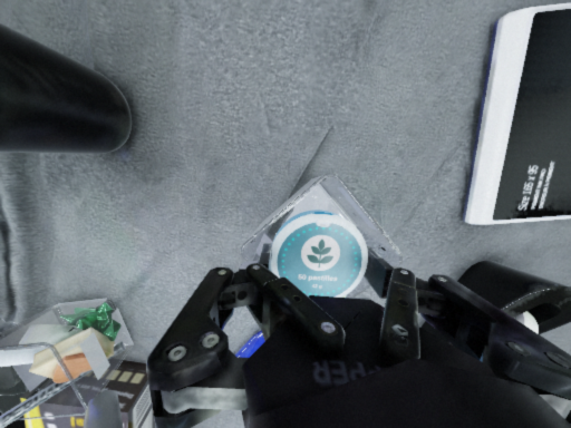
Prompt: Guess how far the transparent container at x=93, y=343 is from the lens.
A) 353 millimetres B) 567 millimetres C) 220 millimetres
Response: C

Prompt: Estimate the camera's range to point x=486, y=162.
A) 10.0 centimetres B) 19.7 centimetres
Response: B

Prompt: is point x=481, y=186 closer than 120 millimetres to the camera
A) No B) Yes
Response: A

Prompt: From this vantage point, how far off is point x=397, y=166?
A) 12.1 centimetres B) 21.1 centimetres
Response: B

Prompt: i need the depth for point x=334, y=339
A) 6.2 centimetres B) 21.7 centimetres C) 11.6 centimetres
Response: A

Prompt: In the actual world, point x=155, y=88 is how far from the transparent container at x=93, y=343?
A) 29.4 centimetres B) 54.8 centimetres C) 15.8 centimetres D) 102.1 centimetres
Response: A

